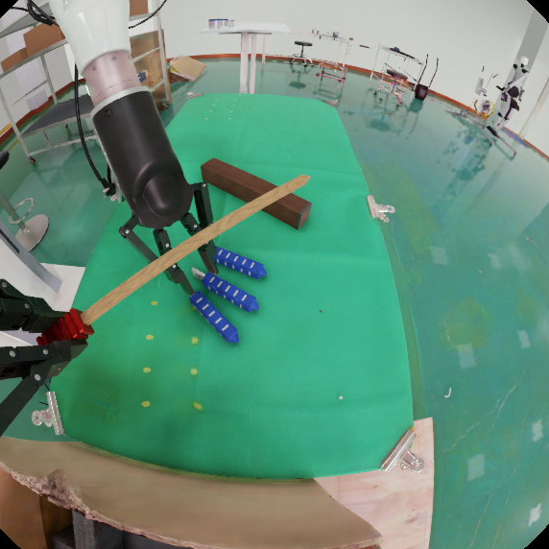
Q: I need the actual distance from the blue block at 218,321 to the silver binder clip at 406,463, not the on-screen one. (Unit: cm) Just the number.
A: 36.4
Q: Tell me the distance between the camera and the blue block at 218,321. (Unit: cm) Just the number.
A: 36.3
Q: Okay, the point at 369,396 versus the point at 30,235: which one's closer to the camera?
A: point at 369,396
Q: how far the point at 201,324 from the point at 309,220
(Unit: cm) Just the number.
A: 29.3
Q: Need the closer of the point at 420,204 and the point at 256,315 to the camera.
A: point at 256,315
